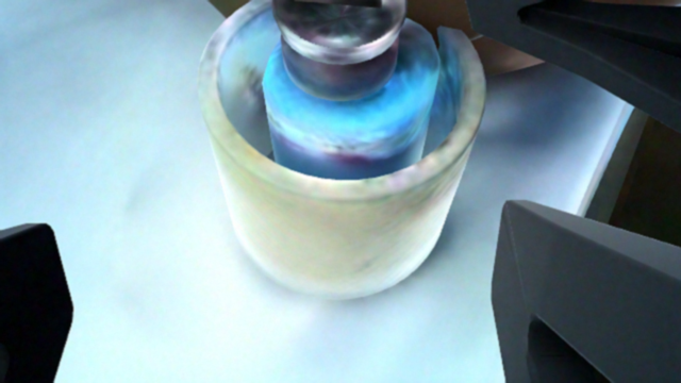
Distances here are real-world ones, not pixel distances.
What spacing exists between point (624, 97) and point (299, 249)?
108 mm

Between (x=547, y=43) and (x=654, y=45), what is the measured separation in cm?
2.6

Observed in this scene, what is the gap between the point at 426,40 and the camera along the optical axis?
0.642 feet

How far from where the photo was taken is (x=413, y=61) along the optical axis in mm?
189

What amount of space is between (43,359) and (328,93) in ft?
0.391

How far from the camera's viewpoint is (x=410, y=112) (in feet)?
0.616

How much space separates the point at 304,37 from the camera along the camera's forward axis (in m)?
0.167

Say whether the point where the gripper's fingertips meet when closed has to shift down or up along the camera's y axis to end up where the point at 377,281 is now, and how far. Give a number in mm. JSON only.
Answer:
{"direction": "down", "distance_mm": 25}

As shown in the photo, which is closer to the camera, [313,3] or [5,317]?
[5,317]

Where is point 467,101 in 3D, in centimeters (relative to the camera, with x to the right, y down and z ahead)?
(4.0, -2.8, 19.2)

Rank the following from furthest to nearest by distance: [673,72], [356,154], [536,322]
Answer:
[356,154]
[673,72]
[536,322]

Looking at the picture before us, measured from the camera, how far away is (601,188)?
1.936 feet

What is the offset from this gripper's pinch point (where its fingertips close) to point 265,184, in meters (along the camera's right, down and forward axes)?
(-0.014, -0.010, 0.103)

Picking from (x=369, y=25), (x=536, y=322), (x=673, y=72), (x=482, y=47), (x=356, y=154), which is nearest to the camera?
(x=536, y=322)

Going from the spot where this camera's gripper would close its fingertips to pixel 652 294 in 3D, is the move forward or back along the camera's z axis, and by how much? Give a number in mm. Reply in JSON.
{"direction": "back", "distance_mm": 37}

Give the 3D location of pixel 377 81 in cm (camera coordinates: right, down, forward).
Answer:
(1.0, -3.1, 17.7)

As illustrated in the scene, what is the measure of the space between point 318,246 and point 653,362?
0.164 metres

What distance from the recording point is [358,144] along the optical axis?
0.191 m

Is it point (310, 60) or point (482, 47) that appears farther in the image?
point (482, 47)

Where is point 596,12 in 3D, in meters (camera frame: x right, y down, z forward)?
(0.065, -0.045, 0.157)

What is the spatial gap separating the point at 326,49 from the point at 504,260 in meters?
0.102

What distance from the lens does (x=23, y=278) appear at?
6.7cm

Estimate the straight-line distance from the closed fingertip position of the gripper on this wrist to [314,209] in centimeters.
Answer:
10.4

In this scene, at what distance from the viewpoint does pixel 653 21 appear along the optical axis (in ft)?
0.507

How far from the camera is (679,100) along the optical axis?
144mm

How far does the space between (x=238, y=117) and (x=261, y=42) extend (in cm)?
2.9

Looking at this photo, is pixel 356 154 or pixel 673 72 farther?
pixel 356 154
